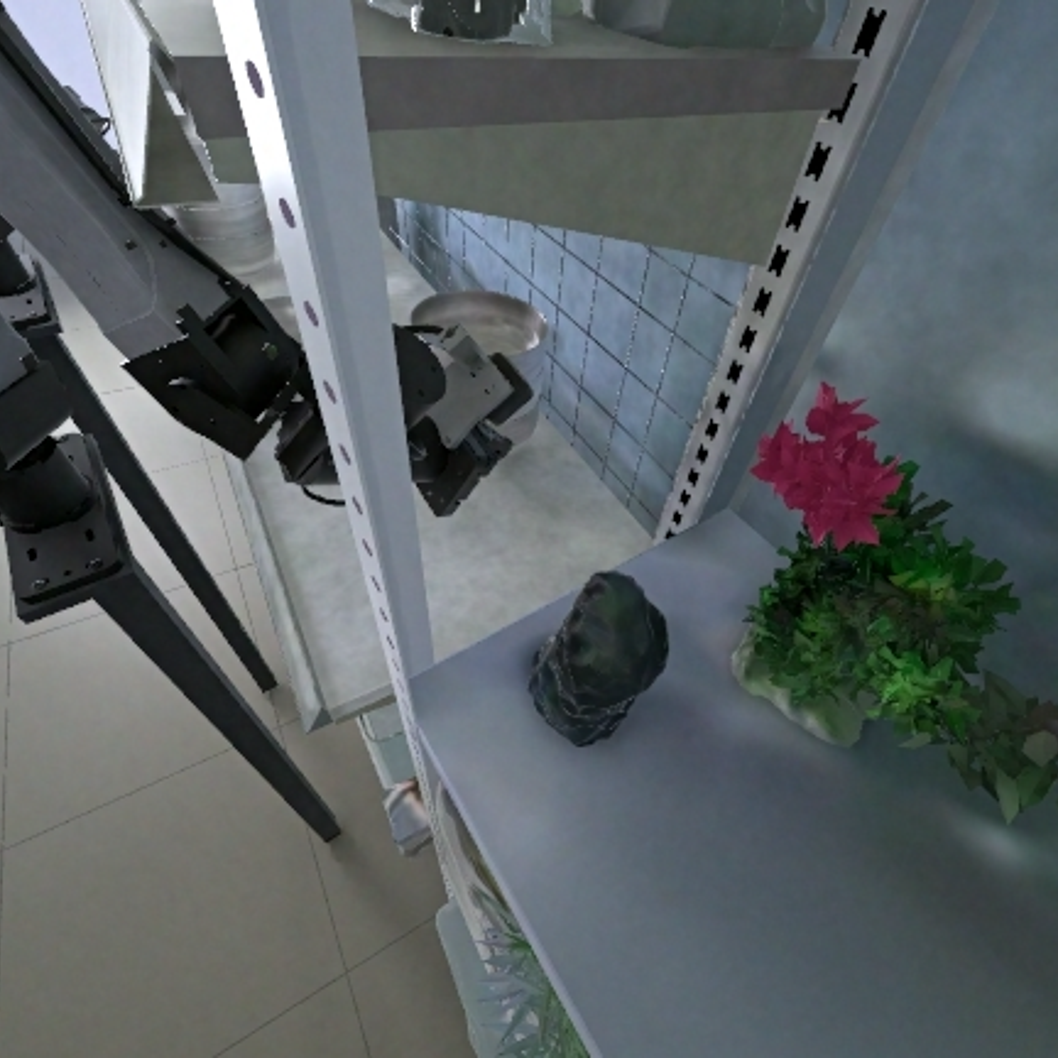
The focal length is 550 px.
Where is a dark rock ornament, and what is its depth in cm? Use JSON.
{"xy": [613, 652], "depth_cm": 24.9}
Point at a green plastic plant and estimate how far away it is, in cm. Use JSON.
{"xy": [855, 652], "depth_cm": 27.5}
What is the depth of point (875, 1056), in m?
0.24
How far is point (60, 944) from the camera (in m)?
1.16
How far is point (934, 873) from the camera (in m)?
0.29
